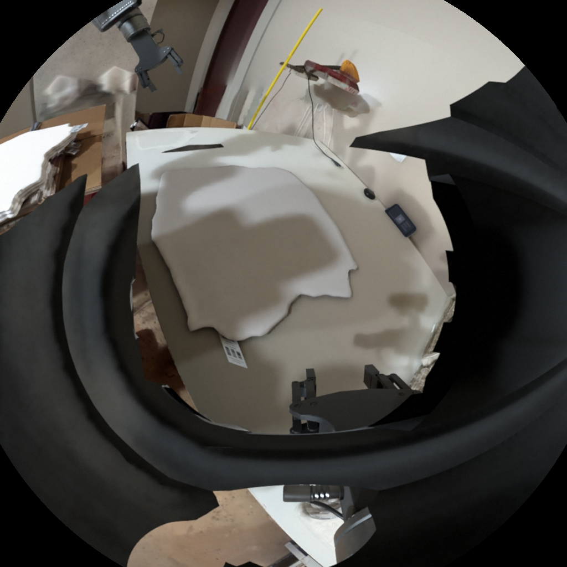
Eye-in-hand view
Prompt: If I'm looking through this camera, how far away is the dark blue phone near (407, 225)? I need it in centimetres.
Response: It's roughly 79.6 centimetres from the lens.

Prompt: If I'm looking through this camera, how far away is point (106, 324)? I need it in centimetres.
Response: It's roughly 1.5 centimetres from the lens.

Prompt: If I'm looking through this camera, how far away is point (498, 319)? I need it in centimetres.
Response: It's roughly 1.1 centimetres from the lens.

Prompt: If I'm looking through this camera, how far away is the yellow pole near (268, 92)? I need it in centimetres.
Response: It's roughly 67.1 centimetres from the lens.

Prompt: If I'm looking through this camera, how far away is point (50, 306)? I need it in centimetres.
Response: It's roughly 1.0 centimetres from the lens.

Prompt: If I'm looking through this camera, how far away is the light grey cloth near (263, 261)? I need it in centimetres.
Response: It's roughly 43.7 centimetres from the lens.

